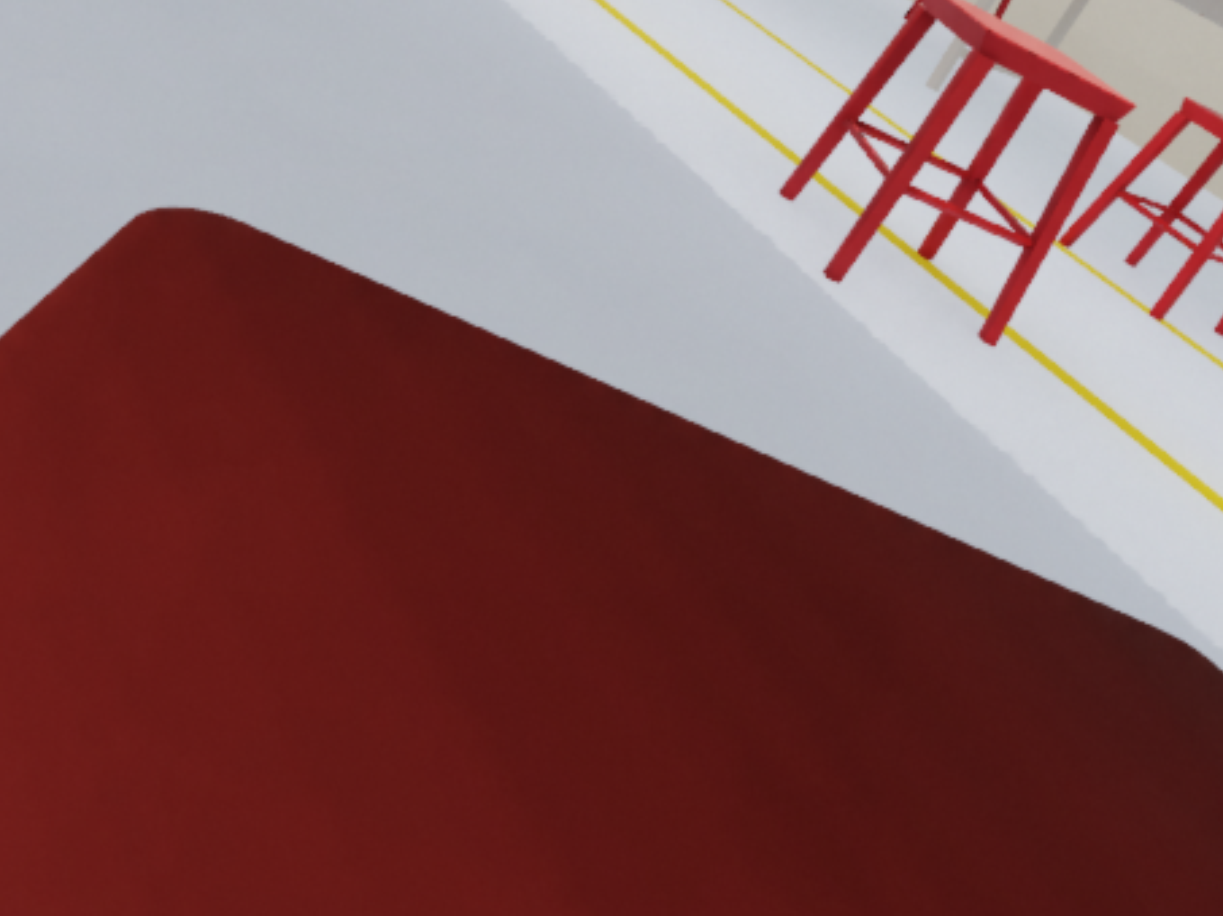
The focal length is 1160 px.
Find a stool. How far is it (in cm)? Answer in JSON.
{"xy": [1056, 71], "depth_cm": 178.2}
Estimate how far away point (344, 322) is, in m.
0.248
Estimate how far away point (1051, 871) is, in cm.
20.7
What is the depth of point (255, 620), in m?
0.171
